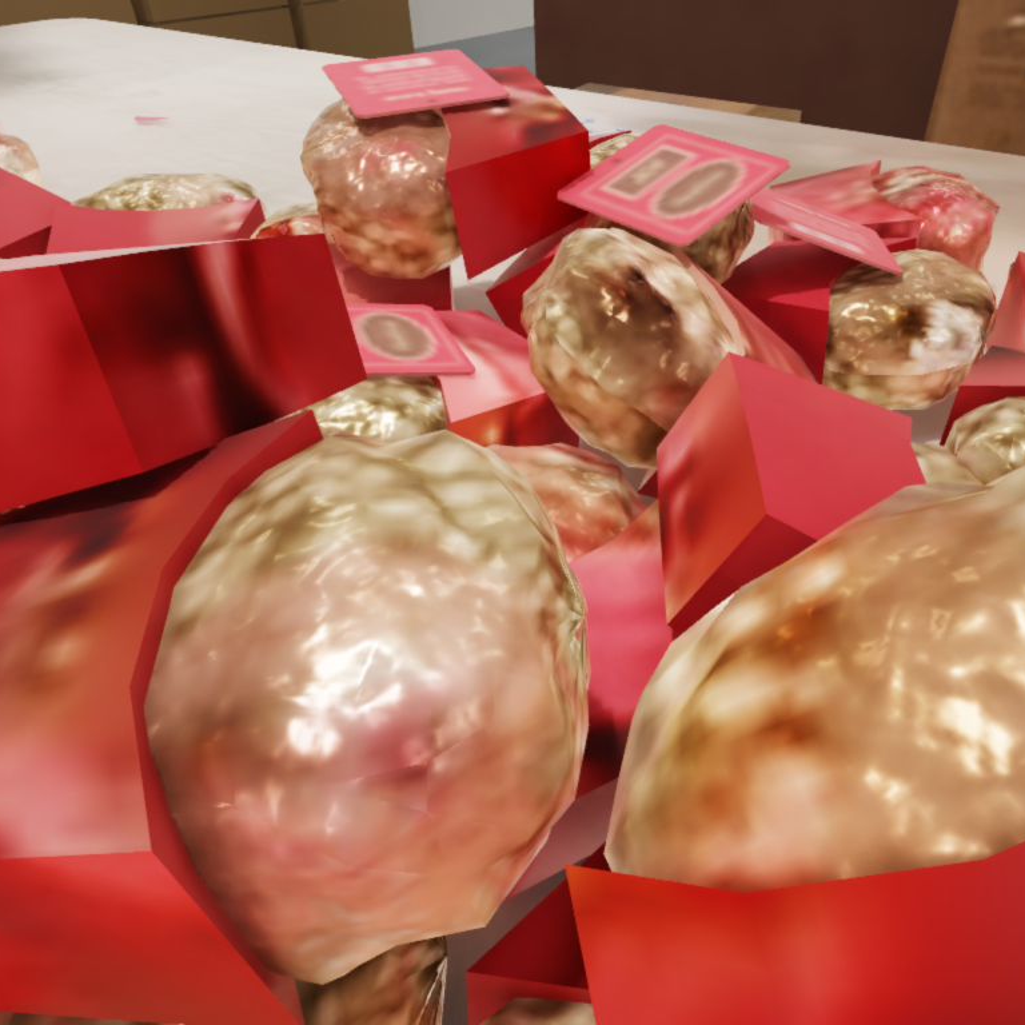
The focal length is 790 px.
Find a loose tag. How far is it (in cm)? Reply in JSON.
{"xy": [860, 236], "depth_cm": 27.1}
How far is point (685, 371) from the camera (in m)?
0.177
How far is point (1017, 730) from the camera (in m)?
0.062
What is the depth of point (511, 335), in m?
0.243
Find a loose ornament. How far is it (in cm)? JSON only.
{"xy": [266, 330], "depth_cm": 13.3}
